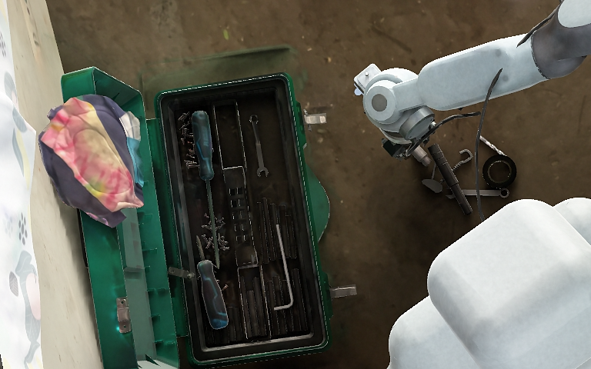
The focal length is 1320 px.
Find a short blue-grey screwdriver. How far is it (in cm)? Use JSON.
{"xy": [209, 294], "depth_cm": 213.0}
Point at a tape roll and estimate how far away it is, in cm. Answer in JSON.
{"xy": [496, 184], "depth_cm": 225.0}
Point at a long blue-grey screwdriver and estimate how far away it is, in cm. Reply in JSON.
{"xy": [198, 134], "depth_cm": 216.9}
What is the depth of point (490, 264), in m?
1.217
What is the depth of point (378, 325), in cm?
226.4
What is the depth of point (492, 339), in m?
1.175
